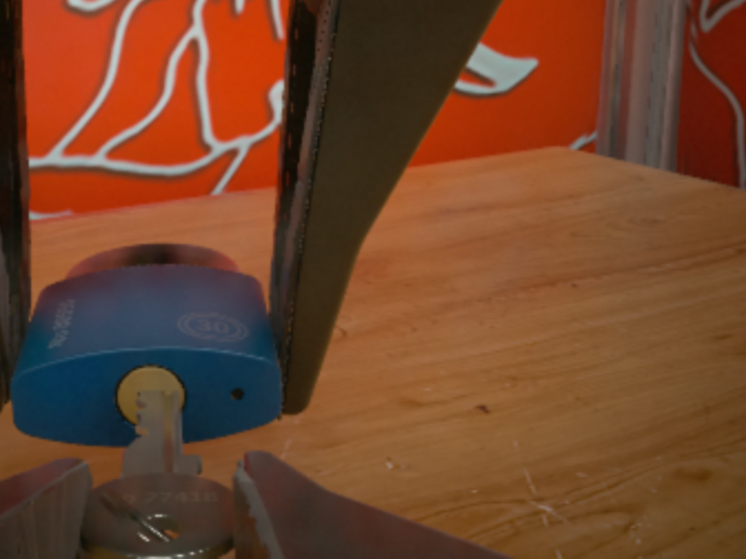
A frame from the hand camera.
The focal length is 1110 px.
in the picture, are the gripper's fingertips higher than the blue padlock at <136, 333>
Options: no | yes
no

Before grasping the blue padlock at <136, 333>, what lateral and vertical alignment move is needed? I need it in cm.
left: 0.5 cm, up: 1.2 cm

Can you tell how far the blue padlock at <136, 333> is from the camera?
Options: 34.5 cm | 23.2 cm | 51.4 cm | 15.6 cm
15.6 cm

